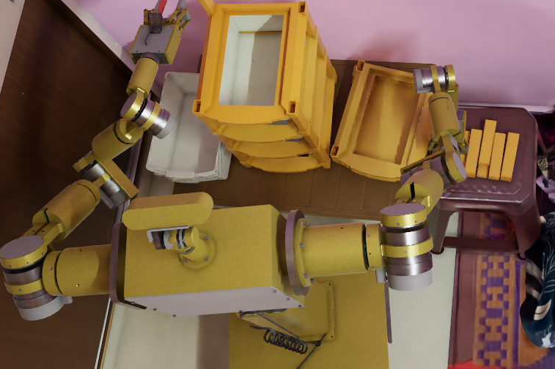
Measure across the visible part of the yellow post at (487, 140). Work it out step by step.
Actual size ≈ 14.0 cm
Endpoints: (483, 164), (491, 120)
Size in pixels = √((491 - 483)² + (164 - 120)²) = 45 px
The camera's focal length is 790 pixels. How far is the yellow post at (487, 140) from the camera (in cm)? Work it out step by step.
Distance from the camera = focal length · actual size / size in pixels = 790 · 14.0 / 45 = 245.8 cm
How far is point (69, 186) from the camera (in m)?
1.83
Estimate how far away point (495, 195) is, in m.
2.33
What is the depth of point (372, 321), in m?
2.45
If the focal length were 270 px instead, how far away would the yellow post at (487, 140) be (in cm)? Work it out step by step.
Distance from the camera = focal length · actual size / size in pixels = 270 · 14.0 / 45 = 84.0 cm
